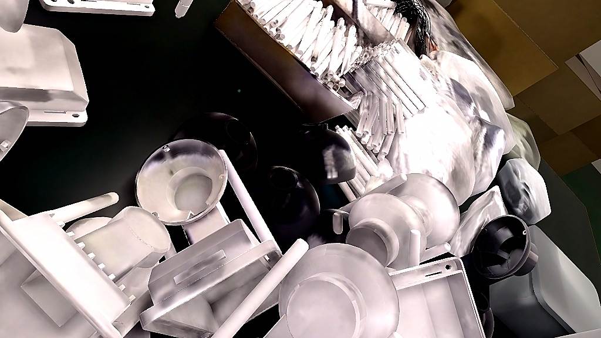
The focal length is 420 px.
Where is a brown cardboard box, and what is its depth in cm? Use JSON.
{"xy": [268, 63], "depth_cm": 62.1}
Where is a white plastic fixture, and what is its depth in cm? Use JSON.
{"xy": [348, 293], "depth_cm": 25.5}
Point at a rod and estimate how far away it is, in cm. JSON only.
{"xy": [327, 18], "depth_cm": 68.1}
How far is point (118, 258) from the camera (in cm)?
28.3
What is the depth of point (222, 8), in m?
0.647
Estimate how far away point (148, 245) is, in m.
0.318
